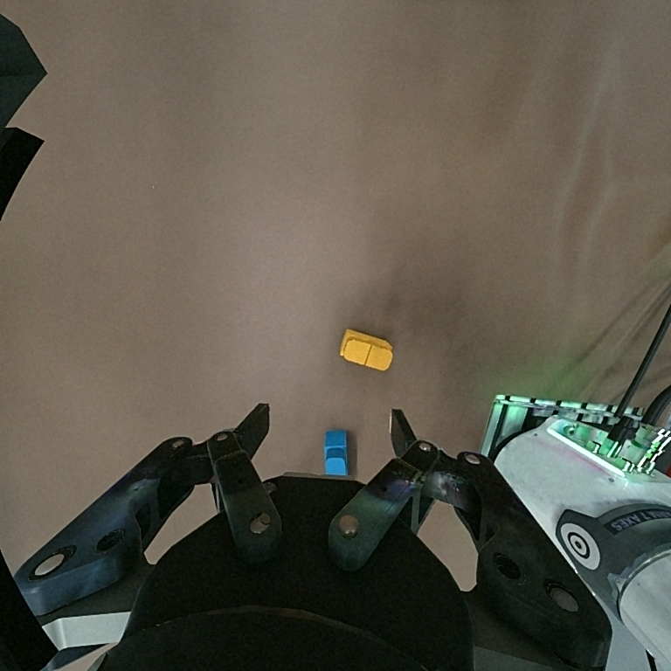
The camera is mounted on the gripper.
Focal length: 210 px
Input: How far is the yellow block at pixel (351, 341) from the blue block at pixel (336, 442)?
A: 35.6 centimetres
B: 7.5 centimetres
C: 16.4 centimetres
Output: C: 16.4 centimetres
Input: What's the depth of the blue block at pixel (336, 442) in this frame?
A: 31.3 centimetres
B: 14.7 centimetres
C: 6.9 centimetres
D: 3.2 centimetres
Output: A: 31.3 centimetres
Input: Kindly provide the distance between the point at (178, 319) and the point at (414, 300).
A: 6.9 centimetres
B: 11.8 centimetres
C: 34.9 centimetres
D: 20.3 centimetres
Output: C: 34.9 centimetres
